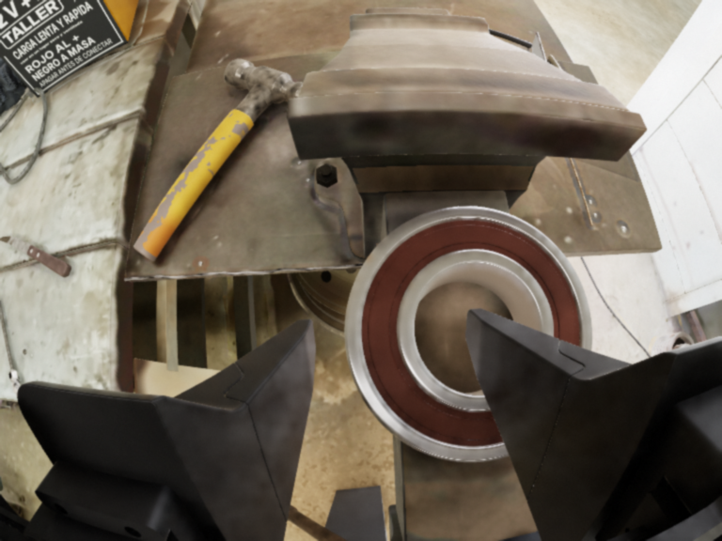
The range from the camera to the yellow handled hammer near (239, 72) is 0.32m.
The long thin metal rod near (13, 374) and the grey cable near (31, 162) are 0.33m apart.
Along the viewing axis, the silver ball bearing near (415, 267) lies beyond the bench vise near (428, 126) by 0.03m.
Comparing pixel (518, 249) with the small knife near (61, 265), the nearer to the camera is pixel (518, 249).
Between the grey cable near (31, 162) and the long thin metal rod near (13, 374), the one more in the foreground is the long thin metal rod.
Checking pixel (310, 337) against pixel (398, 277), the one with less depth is pixel (310, 337).
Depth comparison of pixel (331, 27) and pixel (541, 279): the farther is pixel (331, 27).
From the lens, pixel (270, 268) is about 0.28m away.
